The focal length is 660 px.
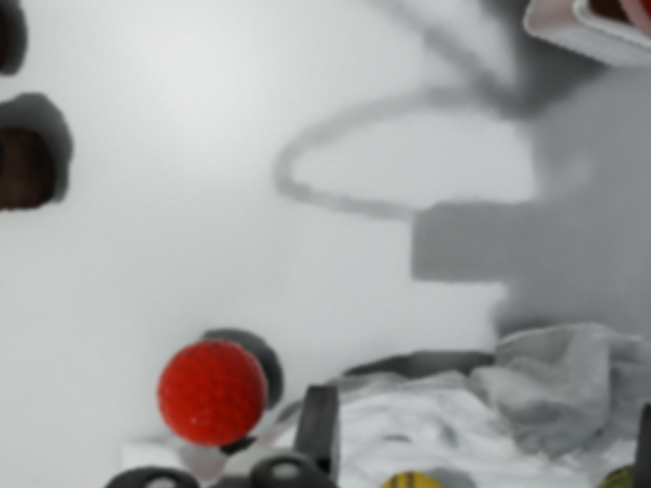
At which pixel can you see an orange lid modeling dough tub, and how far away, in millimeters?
(420, 486), 287 millimeters

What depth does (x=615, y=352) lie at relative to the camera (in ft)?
0.781

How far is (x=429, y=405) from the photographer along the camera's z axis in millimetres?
256

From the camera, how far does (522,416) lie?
226mm

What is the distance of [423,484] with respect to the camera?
289 mm

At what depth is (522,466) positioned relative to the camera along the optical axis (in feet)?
0.861

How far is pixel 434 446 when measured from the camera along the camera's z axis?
0.255 metres

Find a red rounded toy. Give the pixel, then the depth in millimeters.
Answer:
(221, 411), 263 millimeters

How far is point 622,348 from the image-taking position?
0.238m

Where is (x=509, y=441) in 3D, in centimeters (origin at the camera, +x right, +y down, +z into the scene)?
(6.8, 7.4, 23.9)

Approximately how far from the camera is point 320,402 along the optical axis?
13.7cm
